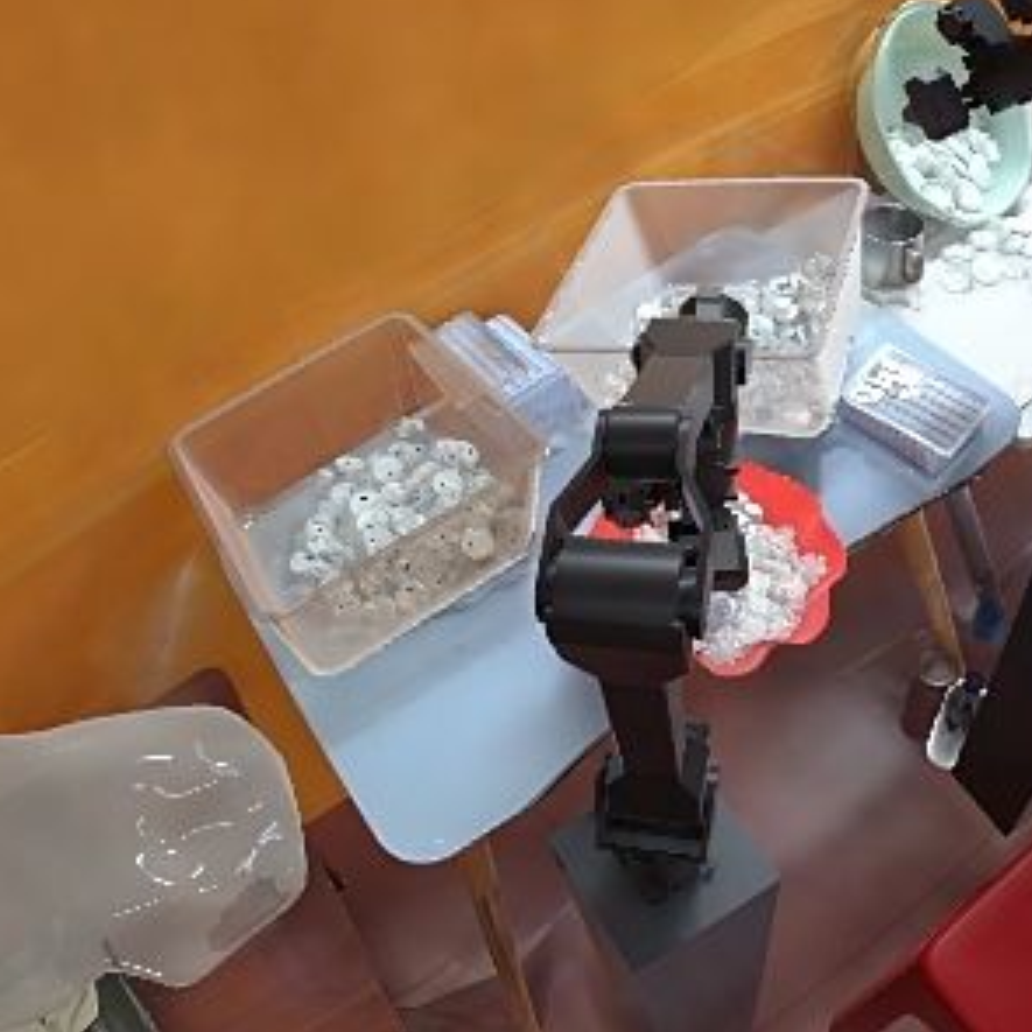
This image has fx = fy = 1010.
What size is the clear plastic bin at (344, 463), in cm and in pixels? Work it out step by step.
Real span ≈ 30.2 cm
Opposite edges: (228, 570), (507, 402)
Span in the image = √((507 − 228)² + (570 − 402)²) = 326 px
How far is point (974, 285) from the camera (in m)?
1.141
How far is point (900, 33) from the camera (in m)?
1.180
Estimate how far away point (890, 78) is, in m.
1.203
